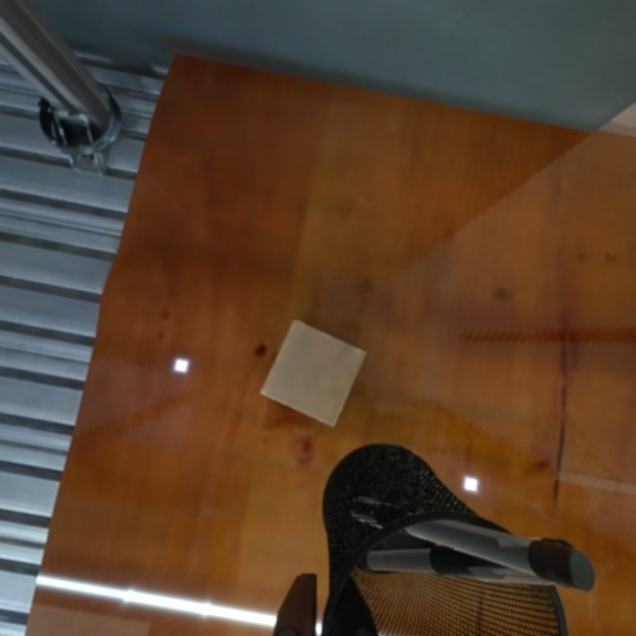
More than 0.095 m between the camera and the black pen holder seen at (345, 546)? Answer yes or no.

Yes.

what's the gap in depth from the light wooden block seen at (310, 389) to pixel (183, 72)
Tell me briefly.

Close to 0.081 m.

Quick one: depth of pixel (160, 545)? Tell me briefly.

That's 0.280 m.

How far is the light wooden block seen at (310, 389) to the black pen holder seen at (345, 546)? Tell me briefly.

0.105 m or so.

